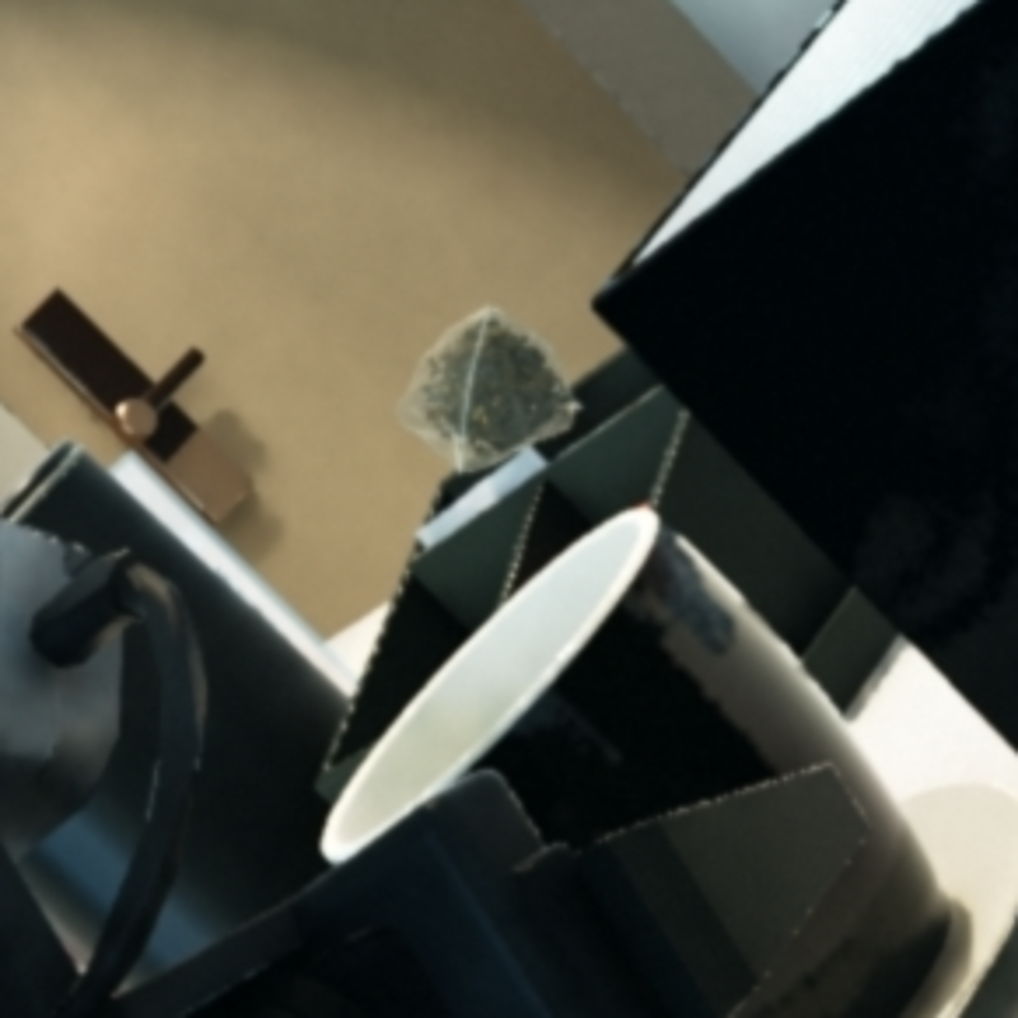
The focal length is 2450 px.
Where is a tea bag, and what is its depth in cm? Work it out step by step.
Location: (498, 397)
Edge pixels: (436, 450), (545, 341)
Size in the image = sqrt((545 - 436)^2 + (450 - 341)^2) = 154 px
Real size ≈ 4.3 cm
Depth = focal length * real size / size in the image = 2450 * 4.3 / 154 = 68.4 cm
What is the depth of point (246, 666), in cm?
77.0
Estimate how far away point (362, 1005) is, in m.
0.365
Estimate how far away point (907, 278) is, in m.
0.269
